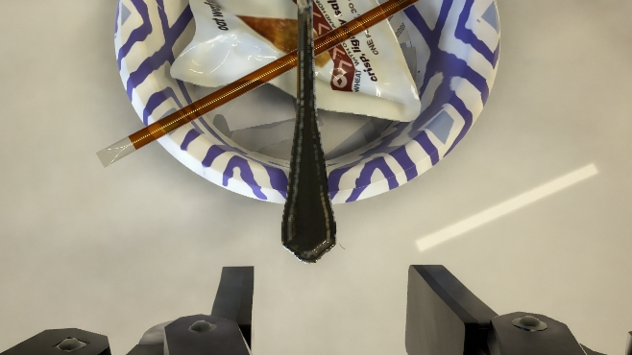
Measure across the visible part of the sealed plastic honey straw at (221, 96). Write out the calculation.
True size ≈ 8.2 cm
Endpoints: (100, 160), (296, 57)
Size in the image = √((296 - 100)² + (160 - 57)²) = 221 px
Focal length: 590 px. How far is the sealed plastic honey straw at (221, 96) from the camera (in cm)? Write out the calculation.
Depth = focal length × true size / size in the image = 590 × 8.2 / 221 = 21.9 cm
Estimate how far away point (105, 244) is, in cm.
24.7
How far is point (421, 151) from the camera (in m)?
0.217
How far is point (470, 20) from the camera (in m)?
0.233
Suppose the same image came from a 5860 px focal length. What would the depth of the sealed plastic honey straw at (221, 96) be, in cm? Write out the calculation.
Depth = focal length × true size / size in the image = 5860 × 8.2 / 221 = 217.4 cm
